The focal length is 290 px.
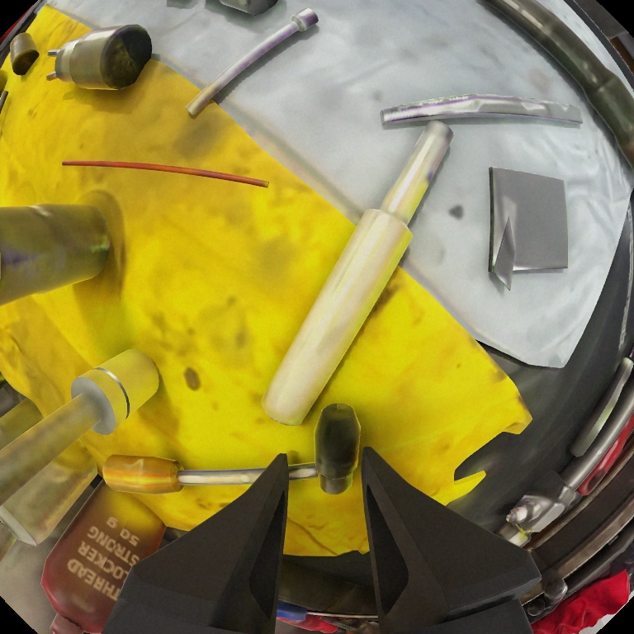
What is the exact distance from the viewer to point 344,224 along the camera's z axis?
92 mm

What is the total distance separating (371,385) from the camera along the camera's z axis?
107 millimetres

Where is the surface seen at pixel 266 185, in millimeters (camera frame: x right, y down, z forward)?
(-17, -43, 87)

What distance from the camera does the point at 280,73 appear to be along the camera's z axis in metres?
0.079

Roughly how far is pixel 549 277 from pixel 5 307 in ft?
0.924

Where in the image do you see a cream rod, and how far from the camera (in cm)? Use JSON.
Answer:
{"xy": [290, 402], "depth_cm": 9.4}

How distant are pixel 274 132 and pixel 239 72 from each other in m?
0.029

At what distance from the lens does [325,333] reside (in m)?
0.088

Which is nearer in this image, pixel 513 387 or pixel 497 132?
pixel 497 132

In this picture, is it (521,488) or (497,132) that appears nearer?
(497,132)

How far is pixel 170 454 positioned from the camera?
0.398ft

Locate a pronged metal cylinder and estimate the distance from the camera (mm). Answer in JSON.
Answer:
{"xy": [112, 60], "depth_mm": 57}

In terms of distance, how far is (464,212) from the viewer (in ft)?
0.297

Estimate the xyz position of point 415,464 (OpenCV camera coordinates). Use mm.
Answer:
(46, 69, 119)

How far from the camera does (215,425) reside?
114 mm

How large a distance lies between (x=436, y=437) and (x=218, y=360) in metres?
0.098

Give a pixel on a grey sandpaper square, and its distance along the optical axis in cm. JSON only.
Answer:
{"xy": [520, 221], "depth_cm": 8.8}

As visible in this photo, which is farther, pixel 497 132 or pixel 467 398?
pixel 467 398

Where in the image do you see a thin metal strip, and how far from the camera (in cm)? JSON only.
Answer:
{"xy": [474, 109], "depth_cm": 7.5}

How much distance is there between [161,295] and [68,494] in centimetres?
13.4

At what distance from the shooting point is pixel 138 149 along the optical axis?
8.4cm
